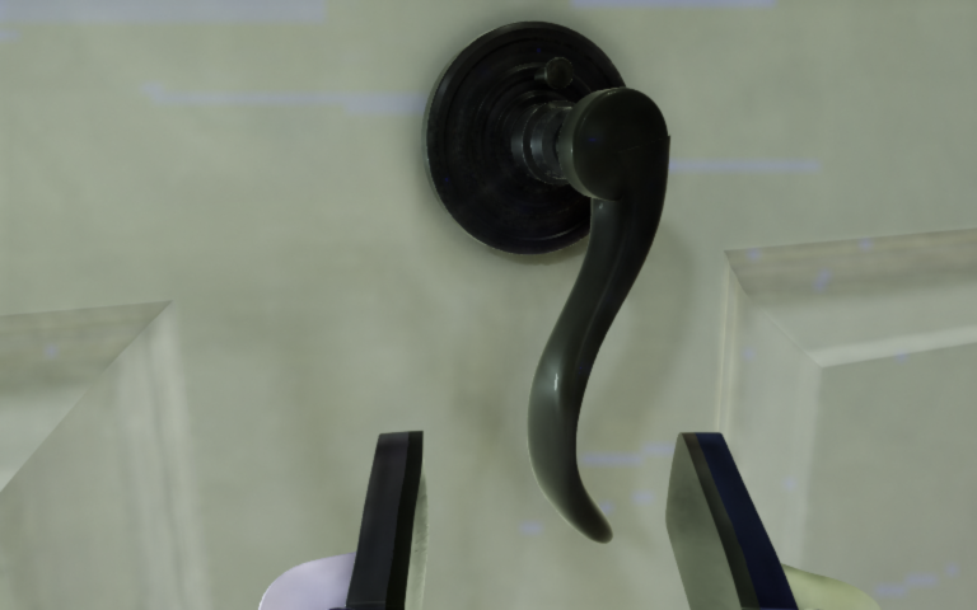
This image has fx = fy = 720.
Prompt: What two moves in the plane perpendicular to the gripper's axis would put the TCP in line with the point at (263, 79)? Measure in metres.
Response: left: 0.068 and up: 0.054

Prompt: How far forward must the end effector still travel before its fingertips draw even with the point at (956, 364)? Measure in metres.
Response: 0.153

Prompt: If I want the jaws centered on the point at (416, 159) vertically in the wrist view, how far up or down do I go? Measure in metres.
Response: up: 0.031

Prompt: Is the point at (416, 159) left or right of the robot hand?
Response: left

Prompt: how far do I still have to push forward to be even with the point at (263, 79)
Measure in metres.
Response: 0.088

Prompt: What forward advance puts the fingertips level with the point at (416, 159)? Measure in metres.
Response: 0.096

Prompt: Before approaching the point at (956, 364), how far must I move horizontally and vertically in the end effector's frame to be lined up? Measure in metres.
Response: right: 0.182 and down: 0.071

